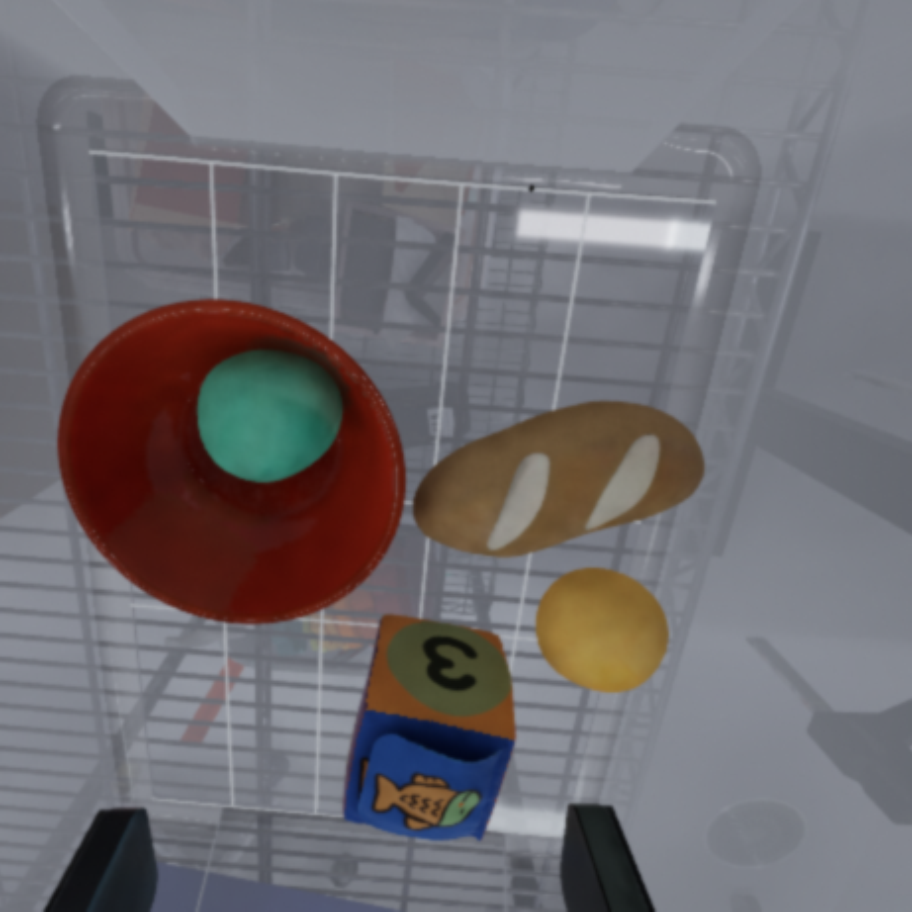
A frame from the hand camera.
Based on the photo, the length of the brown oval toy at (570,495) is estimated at 5 in.
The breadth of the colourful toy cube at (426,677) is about 3 in.
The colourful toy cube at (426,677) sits 11 in from the camera.
